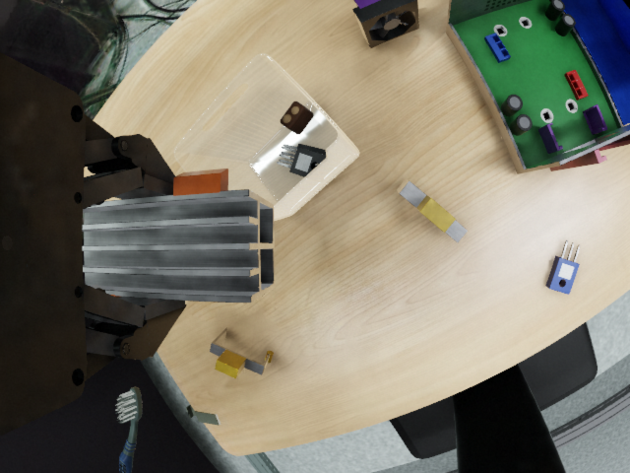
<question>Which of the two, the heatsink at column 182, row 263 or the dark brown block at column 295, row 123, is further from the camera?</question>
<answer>The dark brown block</answer>
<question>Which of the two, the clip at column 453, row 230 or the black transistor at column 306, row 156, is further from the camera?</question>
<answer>The black transistor</answer>
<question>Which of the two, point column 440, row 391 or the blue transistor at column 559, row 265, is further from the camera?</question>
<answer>Point column 440, row 391</answer>
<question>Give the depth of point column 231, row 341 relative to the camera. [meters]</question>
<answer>0.385 meters</answer>
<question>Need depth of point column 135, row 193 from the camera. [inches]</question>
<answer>5.1 inches</answer>
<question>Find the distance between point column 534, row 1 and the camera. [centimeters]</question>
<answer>21.0 centimeters</answer>
